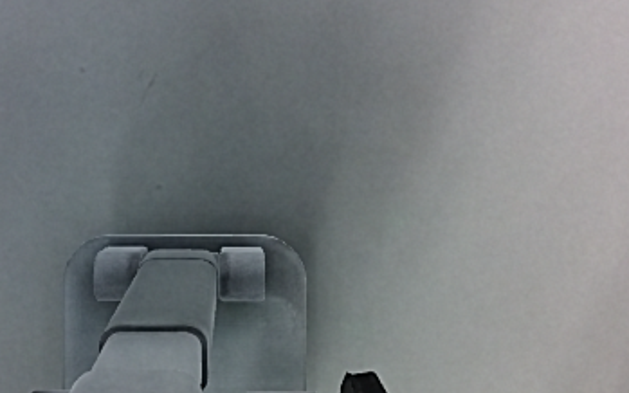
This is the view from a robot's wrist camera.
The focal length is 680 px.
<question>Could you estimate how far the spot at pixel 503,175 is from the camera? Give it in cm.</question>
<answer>24.1</answer>
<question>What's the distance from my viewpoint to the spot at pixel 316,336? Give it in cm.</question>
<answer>23.5</answer>
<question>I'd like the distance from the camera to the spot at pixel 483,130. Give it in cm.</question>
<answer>24.0</answer>
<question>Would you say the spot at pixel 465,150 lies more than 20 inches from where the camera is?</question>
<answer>No</answer>
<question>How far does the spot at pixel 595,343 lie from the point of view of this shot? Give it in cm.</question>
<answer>24.3</answer>
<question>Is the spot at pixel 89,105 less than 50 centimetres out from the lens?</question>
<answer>Yes</answer>
